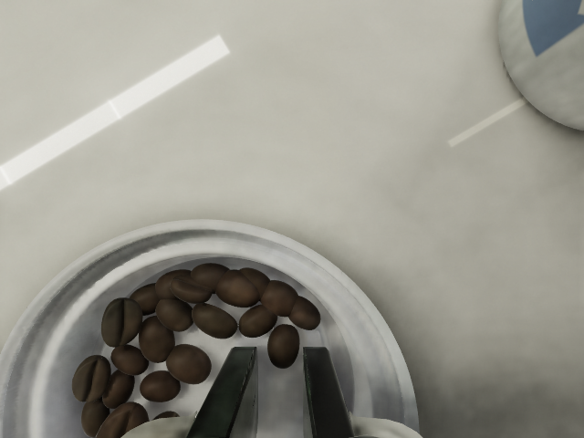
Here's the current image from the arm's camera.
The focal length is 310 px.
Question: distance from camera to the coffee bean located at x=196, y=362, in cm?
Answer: 7.6

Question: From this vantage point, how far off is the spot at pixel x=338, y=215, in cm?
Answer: 8.6

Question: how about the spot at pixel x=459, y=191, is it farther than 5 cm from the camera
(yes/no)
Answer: yes

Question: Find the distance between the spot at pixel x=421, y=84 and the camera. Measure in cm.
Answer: 8.6

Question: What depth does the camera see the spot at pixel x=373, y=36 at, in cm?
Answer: 8.7

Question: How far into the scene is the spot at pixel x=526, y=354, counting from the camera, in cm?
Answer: 8.6

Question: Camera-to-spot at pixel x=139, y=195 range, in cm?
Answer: 8.6

